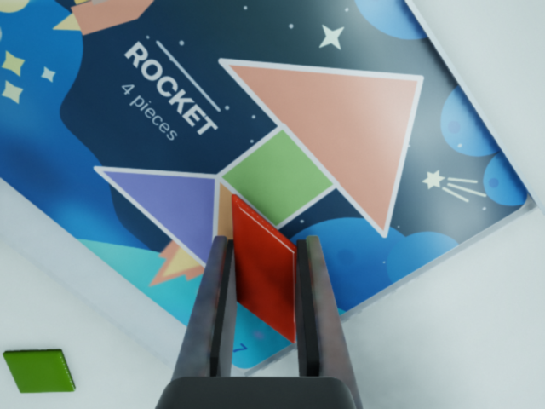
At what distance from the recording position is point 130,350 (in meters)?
0.239

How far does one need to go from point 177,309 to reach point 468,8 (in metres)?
0.157

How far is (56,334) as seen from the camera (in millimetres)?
234

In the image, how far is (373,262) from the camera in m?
0.183

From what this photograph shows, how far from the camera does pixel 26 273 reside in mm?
215

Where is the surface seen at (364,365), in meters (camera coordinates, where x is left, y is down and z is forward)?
(-0.048, 0.084, 0.245)

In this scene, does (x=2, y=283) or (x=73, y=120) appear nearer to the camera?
(x=73, y=120)

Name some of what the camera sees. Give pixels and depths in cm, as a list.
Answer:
- green tangram square (53,364): 23.9 cm

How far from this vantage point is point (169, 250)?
18.0cm

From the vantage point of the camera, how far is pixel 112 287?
0.608ft

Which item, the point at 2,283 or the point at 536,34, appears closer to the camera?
the point at 536,34

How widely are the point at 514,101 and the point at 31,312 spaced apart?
0.232 meters

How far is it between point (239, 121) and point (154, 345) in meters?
0.101

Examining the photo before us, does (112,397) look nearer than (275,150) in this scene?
No

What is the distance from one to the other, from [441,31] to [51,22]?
0.128 metres

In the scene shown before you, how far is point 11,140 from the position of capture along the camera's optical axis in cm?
16.0

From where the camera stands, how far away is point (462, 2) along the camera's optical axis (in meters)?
0.159

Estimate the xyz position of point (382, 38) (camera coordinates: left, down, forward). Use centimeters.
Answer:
(-3.4, -5.0, 14.3)
